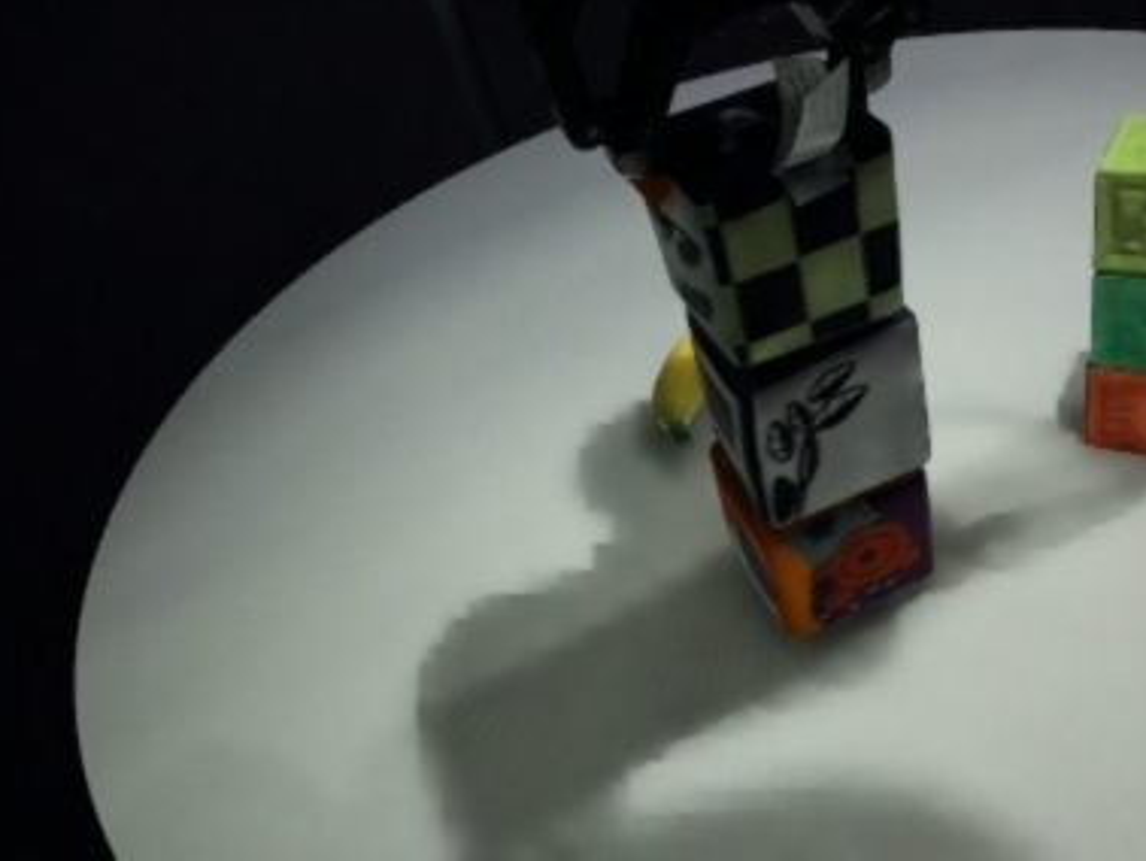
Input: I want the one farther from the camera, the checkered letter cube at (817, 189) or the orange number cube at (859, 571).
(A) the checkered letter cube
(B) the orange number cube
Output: B
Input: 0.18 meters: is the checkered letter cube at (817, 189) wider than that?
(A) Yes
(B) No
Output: B
